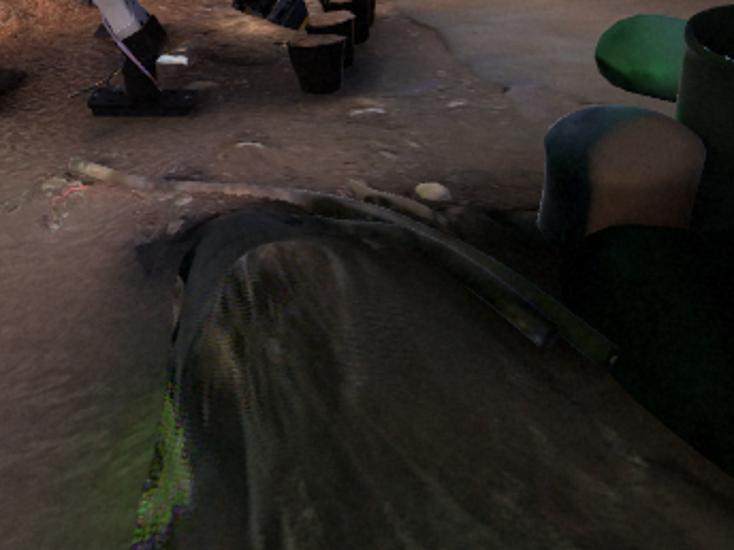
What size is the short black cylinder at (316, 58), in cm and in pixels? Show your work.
Real size ≈ 10.9 cm
Edge pixels: (316, 34), (316, 93)
Size in pixels = 93 - 34 = 59 px
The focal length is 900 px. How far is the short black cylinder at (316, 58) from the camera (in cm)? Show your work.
Distance from the camera = focal length × real size / size in pixels = 900 × 10.9 / 59 = 166.3 cm
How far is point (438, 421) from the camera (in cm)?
93.2
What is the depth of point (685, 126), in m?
1.090
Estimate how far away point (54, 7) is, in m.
2.104
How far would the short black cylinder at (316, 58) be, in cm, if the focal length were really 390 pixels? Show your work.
Distance from the camera = focal length × real size / size in pixels = 390 × 10.9 / 59 = 72.1 cm
